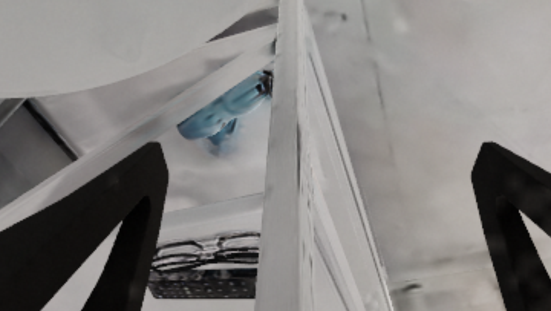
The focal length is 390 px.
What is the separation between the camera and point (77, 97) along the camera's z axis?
33.19 inches

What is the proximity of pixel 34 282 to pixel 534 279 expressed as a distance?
0.103 meters

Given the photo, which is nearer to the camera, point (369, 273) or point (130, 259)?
point (130, 259)

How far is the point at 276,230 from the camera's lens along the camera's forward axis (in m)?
0.310

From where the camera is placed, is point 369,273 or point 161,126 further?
point 369,273

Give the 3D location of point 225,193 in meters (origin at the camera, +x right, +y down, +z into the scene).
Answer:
(-0.124, 0.094, 1.035)

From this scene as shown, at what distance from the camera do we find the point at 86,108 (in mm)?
862

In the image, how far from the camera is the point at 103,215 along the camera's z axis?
8.3 centimetres

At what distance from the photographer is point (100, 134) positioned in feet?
2.990

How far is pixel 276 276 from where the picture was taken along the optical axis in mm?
282

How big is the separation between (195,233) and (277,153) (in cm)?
13.0

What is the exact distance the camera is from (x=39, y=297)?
0.067 metres

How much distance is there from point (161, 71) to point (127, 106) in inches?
4.92

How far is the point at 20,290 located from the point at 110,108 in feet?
2.835

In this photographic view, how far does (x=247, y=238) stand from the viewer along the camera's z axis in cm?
43.0

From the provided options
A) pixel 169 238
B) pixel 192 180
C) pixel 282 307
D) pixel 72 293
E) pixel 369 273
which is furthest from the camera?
pixel 369 273

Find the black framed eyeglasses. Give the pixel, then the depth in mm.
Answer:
(248,253), 432 mm

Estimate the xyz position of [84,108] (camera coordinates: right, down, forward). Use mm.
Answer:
(-403, -104, 862)
